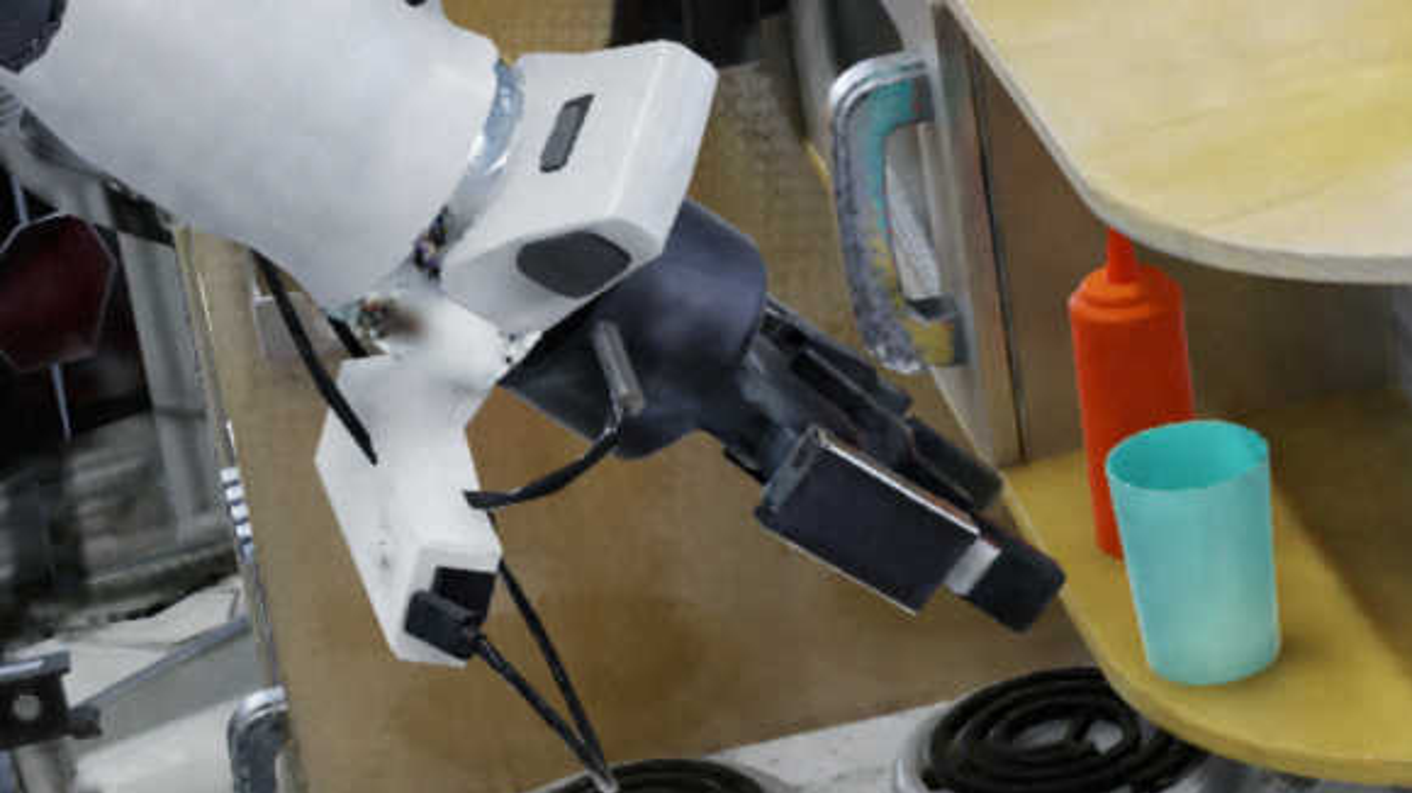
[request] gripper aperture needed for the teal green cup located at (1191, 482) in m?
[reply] 0.04 m
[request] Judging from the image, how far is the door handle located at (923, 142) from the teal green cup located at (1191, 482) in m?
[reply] 0.20 m
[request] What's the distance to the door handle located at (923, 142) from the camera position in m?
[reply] 1.90 m
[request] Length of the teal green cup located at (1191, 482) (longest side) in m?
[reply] 0.08 m
